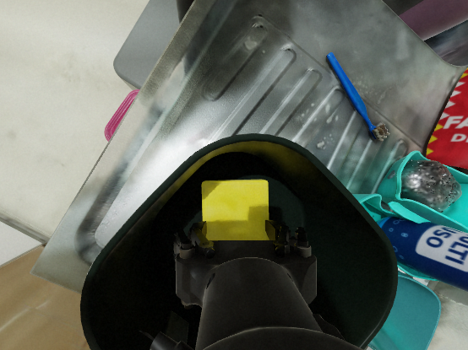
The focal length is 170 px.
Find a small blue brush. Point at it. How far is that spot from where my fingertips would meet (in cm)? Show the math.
Where the fingertips would meet: pixel (235, 222), depth ~ 22.6 cm
Small blue brush: pixel (344, 79), depth ~ 24.1 cm
Forward = object depth - fingertip depth = 24.1 - 22.6 = 1.5 cm
Right of the fingertips ~ 16.1 cm
Down from the fingertips ~ -20.2 cm
Total distance = sqrt(forward**2 + right**2 + down**2) = sqrt(1.5**2 + 16.1**2 + (-20.2)**2) = 25.9 cm
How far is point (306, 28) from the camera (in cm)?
23.6
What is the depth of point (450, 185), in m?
0.225
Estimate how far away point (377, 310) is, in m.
0.149
